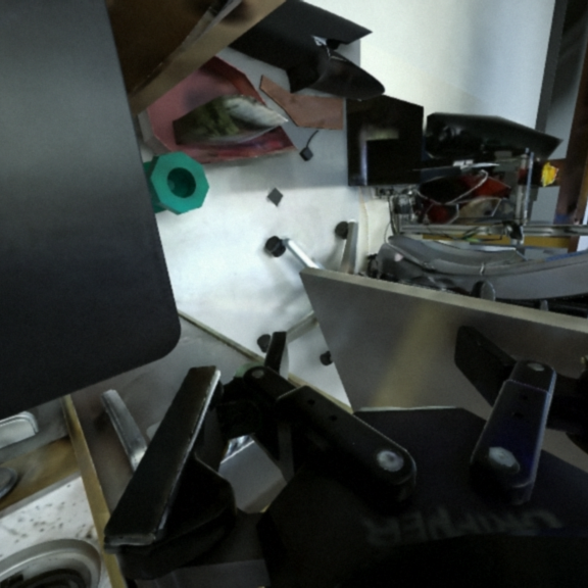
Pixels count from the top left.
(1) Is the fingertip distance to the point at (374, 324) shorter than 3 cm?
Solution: No.
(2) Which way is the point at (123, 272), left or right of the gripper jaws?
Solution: left
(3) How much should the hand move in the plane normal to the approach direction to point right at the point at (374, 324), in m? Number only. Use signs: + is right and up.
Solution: [0.012, -0.011]
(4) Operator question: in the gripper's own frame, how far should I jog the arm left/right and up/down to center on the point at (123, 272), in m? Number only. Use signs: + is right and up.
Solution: [-0.151, 0.026]
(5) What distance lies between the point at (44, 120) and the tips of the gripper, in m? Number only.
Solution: 0.203
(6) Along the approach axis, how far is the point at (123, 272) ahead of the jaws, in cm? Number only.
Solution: 3.4
